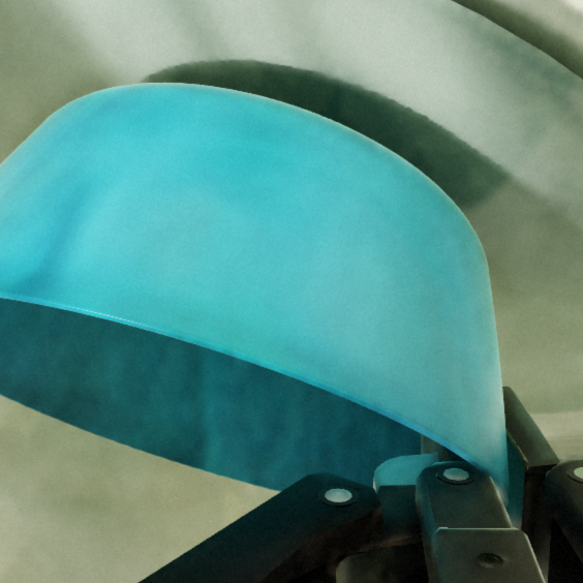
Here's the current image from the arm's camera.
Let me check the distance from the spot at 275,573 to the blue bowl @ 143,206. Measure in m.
0.052 m
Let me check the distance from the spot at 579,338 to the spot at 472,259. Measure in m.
0.086 m
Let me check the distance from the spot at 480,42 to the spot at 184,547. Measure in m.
0.246 m
